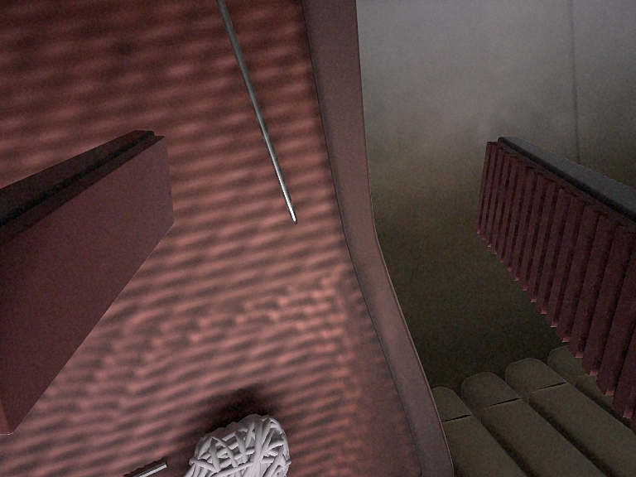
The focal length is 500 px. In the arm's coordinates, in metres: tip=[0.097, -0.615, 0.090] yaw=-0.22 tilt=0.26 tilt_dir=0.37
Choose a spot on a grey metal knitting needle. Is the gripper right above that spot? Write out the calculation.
Grey metal knitting needle: pixel (244, 76)
Where the gripper would land: (295, 159)
Error right in the image: about -0.017 m
Error up in the image: about 0.025 m
Image right, in the arm's axes = (cos(yaw), sin(yaw)) = (cos(-0.22), sin(-0.22)) = (0.976, -0.218)
Image up, in the arm's axes = (-sin(yaw), cos(yaw)) = (0.218, 0.976)
Move = error right * image right + error up * image up = -0.017 * (0.976, -0.218) + 0.025 * (0.218, 0.976) = (-0.011, 0.028) m
Goal = tip + move = (0.097, -0.615) + (-0.011, 0.028) = (0.086, -0.587) m
Length of the move = sqrt((-0.011)^2 + 0.028^2) = 0.030 m
Lined up (within 0.02 m)? 0.030 >= 0.02, so no
